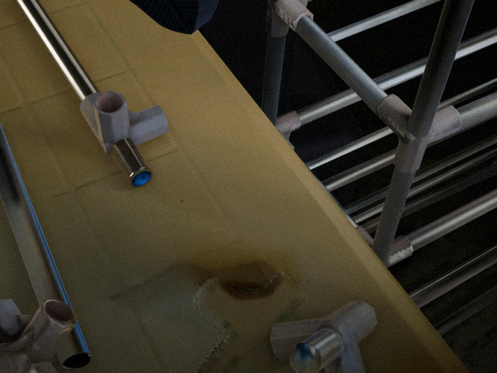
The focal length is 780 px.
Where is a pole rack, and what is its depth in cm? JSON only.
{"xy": [405, 122], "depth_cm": 73.3}
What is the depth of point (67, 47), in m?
0.726
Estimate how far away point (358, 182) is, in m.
1.542
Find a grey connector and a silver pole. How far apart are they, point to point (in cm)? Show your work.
Grey connector: at (313, 352), depth ~ 49.4 cm
Silver pole: at (48, 33), depth ~ 73.6 cm
Offset in the image plane ~ 33.9 cm
Depth offset = 73.6 - 49.4 = 24.2 cm
Distance = sqrt(offset in the image plane**2 + depth offset**2) = sqrt(33.9**2 + 24.2**2) = 41.7 cm
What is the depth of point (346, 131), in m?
1.401
